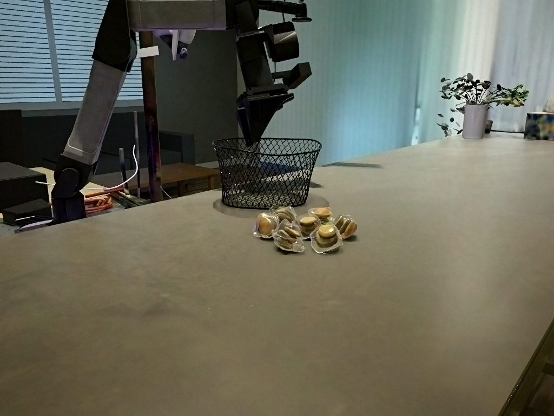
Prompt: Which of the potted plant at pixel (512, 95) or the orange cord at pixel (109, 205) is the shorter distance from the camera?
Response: The orange cord

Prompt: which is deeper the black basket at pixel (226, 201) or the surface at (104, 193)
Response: The surface at (104, 193)

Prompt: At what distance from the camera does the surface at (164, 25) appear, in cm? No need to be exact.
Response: Around 84 centimetres

